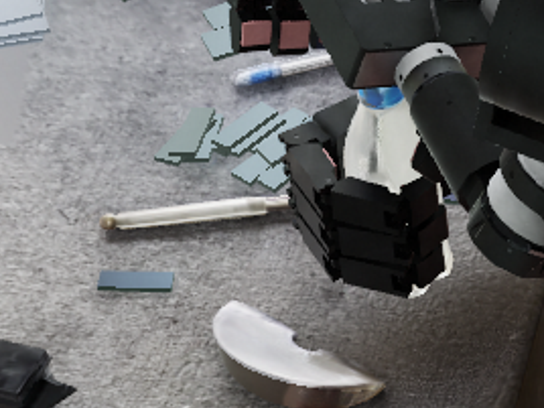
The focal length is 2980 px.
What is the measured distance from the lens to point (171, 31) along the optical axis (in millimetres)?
2748

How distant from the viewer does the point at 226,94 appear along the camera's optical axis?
2.664m

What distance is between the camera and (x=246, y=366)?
2.334m

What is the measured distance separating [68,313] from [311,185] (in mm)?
300

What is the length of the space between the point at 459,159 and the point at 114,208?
0.659m

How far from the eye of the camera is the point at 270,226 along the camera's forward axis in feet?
8.253

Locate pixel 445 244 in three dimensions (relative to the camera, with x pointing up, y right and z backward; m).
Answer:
(-0.032, 0.135, -2.322)

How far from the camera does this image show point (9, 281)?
2.511 metres

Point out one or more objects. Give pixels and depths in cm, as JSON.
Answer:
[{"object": "water bottle", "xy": [384, 155], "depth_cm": 223.9}, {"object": "slender rod", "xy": [252, 206], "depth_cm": 251.7}]

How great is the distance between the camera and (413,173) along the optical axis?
2.249 metres

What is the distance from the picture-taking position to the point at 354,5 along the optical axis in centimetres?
203.4

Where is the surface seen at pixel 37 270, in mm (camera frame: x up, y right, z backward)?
(-56, -198, -2516)

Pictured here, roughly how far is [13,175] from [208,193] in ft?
0.599

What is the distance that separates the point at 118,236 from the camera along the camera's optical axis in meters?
2.535

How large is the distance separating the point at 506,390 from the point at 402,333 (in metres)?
0.111
